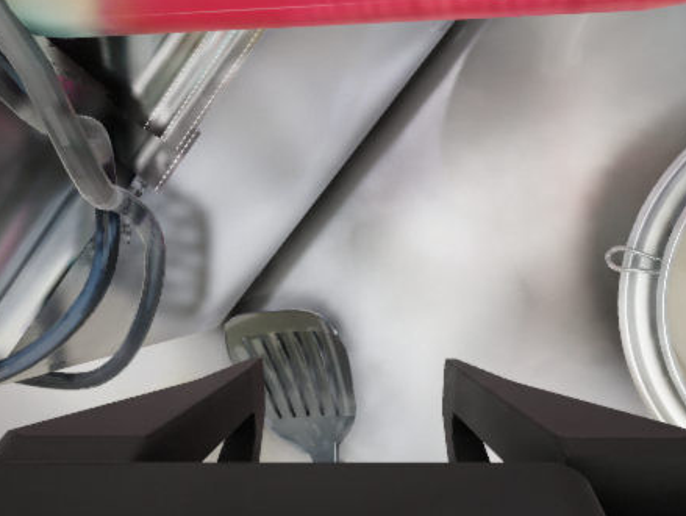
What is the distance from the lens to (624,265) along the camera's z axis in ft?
1.145

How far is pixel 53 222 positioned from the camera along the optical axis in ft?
0.902

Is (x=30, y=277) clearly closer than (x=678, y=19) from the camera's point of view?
Yes

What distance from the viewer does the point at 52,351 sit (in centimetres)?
27.6

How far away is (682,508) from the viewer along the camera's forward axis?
7.6cm

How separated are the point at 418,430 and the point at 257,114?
0.268 m

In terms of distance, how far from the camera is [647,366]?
1.142 ft

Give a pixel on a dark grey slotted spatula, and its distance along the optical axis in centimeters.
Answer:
(300,435), 48.6 centimeters

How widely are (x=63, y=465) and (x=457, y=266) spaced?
41.0cm

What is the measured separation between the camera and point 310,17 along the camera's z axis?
0.163m

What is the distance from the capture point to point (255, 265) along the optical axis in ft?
1.555

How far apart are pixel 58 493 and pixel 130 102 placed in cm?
20.6

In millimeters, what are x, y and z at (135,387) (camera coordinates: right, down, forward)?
(-166, 103, 533)

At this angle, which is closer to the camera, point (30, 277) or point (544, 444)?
point (544, 444)

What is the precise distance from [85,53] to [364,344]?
29.2 centimetres

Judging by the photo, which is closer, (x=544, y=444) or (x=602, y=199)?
(x=544, y=444)

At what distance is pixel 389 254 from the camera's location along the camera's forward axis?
47.9 cm

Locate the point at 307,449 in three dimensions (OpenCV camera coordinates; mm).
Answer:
(-26, 140, 485)
